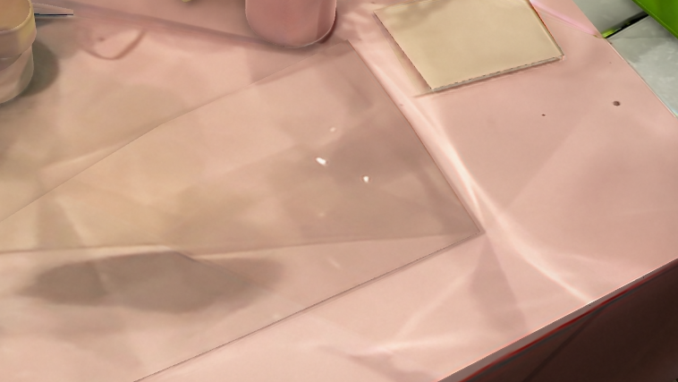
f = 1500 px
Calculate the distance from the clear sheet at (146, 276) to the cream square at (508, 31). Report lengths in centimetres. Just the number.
35.3

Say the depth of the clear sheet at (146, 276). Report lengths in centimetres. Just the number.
102.2

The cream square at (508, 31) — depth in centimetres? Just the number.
117.2

